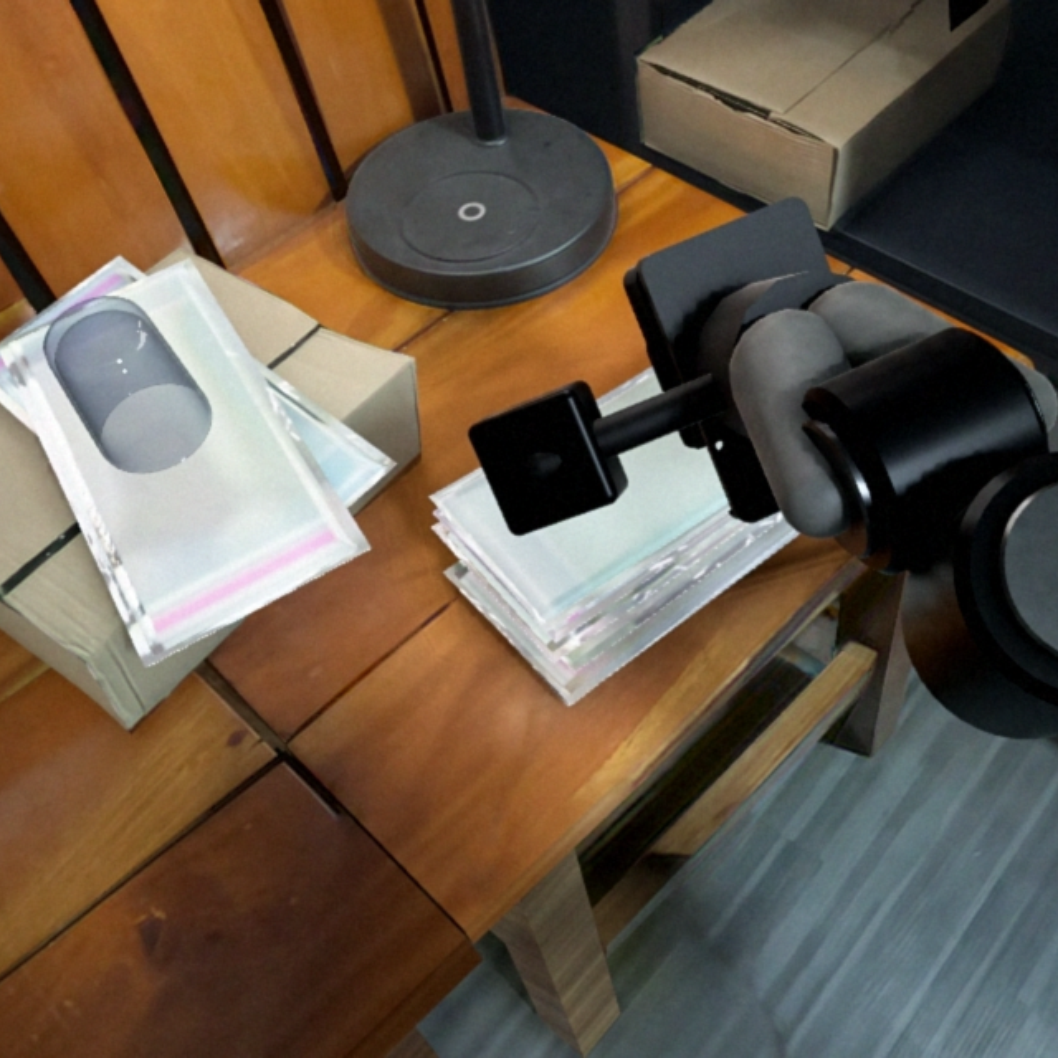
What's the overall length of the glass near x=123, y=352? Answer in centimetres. 7.6 centimetres
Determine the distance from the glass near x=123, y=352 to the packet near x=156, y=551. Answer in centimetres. 8.4 centimetres
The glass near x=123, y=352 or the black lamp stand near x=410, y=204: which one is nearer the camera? The glass
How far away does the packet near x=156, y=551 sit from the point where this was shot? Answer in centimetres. 52.1 centimetres
